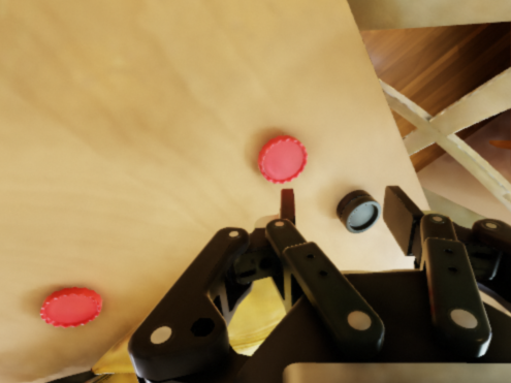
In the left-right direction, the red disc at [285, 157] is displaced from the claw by 3 cm left.
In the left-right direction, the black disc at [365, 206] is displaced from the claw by 3 cm right.
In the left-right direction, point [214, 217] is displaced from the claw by 8 cm left.
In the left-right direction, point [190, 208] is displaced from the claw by 9 cm left.
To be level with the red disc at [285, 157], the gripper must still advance 2 cm.
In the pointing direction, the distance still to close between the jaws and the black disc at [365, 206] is 5 cm.
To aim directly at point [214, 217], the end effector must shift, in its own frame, down.
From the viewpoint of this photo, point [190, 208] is 18 cm away.
